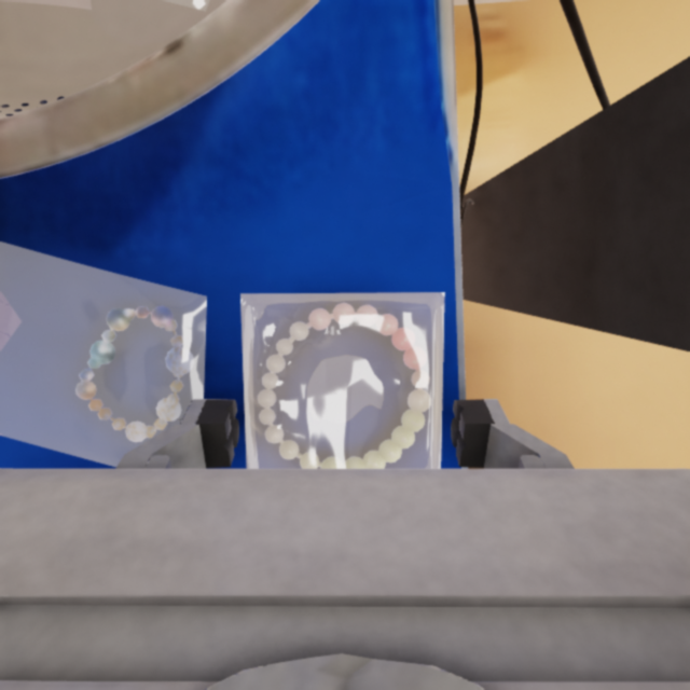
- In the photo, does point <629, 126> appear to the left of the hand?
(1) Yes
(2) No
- (2) No
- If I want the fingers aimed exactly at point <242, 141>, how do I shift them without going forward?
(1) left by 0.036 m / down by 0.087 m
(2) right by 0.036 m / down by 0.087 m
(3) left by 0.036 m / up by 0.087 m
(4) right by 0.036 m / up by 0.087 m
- (3) left by 0.036 m / up by 0.087 m
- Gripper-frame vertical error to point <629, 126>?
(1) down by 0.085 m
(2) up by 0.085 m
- (2) up by 0.085 m
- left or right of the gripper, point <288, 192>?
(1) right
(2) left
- (2) left
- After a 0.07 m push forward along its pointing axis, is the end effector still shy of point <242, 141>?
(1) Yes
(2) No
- (2) No
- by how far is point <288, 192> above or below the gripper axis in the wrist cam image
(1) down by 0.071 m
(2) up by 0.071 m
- (2) up by 0.071 m
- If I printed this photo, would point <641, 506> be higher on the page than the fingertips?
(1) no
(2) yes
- (1) no
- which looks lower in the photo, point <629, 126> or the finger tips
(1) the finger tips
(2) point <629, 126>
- (1) the finger tips
